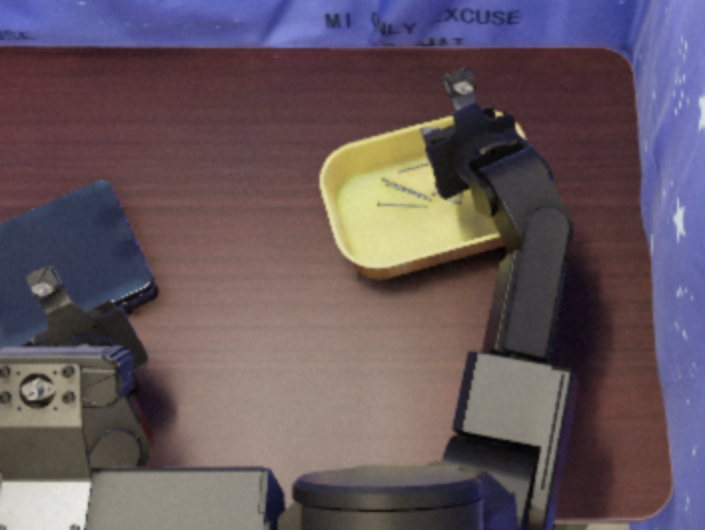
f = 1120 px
How far does the surface at (508,359) sit from the surface at (12,345)? (in feet) -> 1.9 feet.
what is distance of the surface at (592,443) to the camera
(in feet) -> 4.0 feet.
The surface at (508,359) is it farther from camera than the surface at (658,395)? (Y/N) -> N.
dist the surface at (192,213) to the surface at (594,335)? (in feet) -> 1.6 feet.
